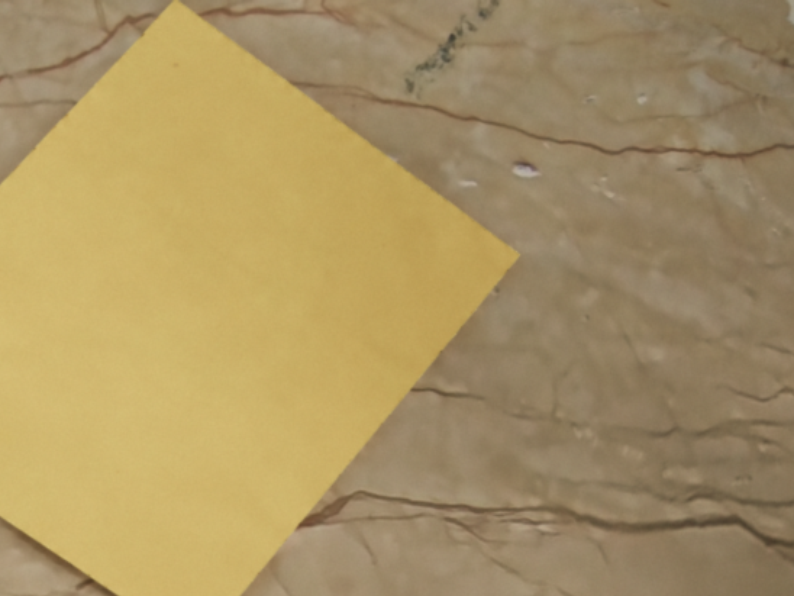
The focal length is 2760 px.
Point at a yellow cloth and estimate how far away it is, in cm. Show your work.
Position in the image: (271, 253)
Endpoints: (0, 184), (346, 468)
Span in the image = √((346 - 0)² + (468 - 184)²) = 448 px
True span ≈ 14.5 cm
Distance = focal length × true span / span in the image = 2760 × 14.5 / 448 = 89.3 cm
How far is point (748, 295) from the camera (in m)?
0.885
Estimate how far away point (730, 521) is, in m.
0.871
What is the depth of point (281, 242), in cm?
89.3
